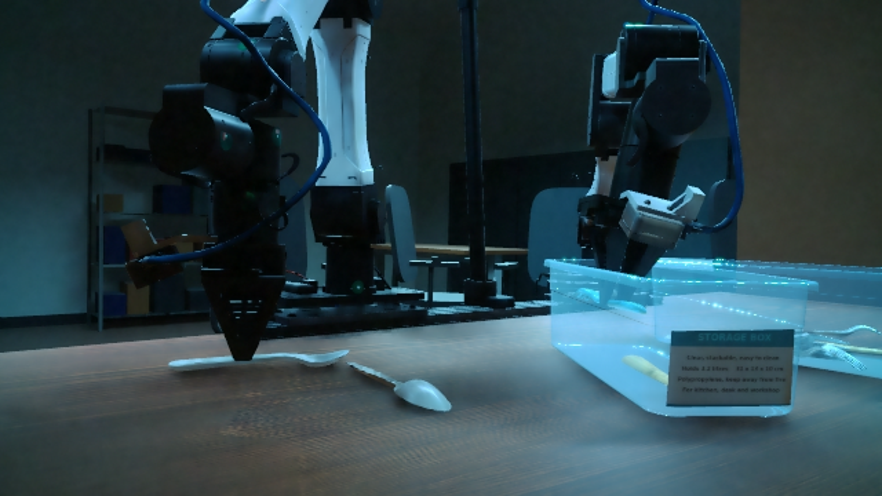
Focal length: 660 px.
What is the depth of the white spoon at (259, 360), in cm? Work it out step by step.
Real size ≈ 15.1 cm
Edges: (168, 365), (342, 357)
Apparent size = √((342 - 168)² + (365 - 357)²) = 174 px
Depth = focal length · real size / apparent size = 660 · 15.1 / 174 = 57.3 cm
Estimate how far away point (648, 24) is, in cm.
72.6
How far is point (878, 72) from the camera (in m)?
1.266
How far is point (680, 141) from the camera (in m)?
0.586
